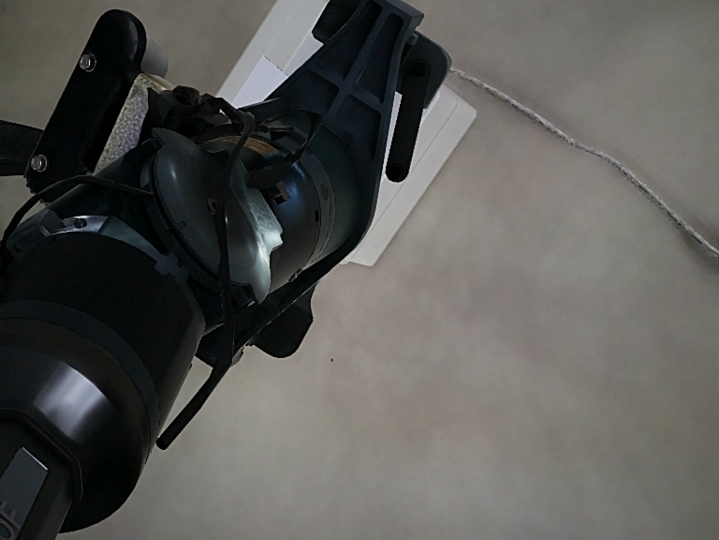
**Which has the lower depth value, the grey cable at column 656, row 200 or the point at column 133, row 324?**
the point at column 133, row 324

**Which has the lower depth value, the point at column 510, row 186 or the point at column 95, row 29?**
the point at column 95, row 29

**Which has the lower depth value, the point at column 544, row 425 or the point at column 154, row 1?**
the point at column 544, row 425

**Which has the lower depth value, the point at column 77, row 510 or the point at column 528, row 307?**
the point at column 77, row 510

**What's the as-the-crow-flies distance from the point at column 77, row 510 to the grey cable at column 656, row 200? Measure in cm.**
32.4cm

